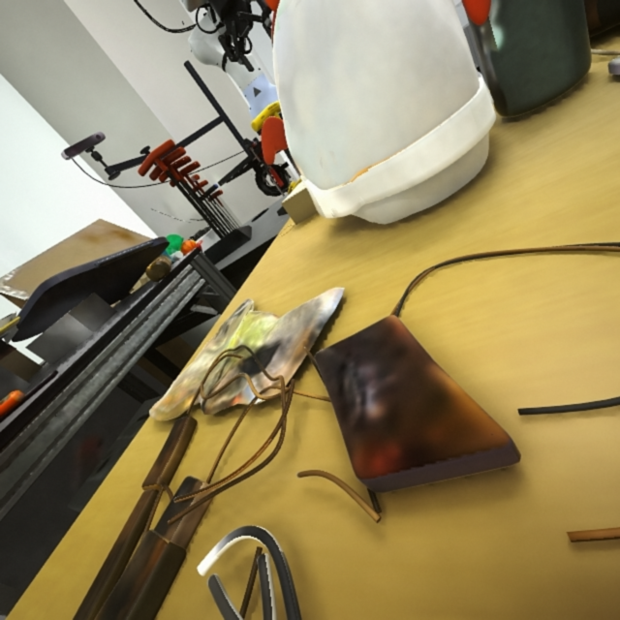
- the longest red hex key near (169, 144) vs the spot at pixel (556, 32), which is further away
[A] the longest red hex key near (169, 144)
[B] the spot at pixel (556, 32)
- [A]
- How much distance separates the camera from the dark adapter near (395, 418)?
[A] 56 millimetres
[B] 112 millimetres
- [B]
- What depth would a depth sensor at the camera report for the spot at pixel (394, 127)?
[A] 93 millimetres
[B] 141 millimetres
[C] 213 millimetres
[D] 61 millimetres
- [C]
- Which of the spot at pixel (282, 108) and the spot at pixel (400, 122) is at the front, depth-wise?
[A] the spot at pixel (282, 108)
[B] the spot at pixel (400, 122)
- [B]
- Would you say the spot at pixel (336, 301) sits under 370 millimetres away from the camera?
[A] No
[B] Yes
- [B]
- How far is the white plush toy near (393, 80) from where the picture was taken?
[A] 197 millimetres
[B] 117 millimetres
- [A]
- Find the depth of the spot at pixel (44, 342).
[A] 390 millimetres
[B] 1014 millimetres
[C] 1635 millimetres
[D] 628 millimetres
- [D]
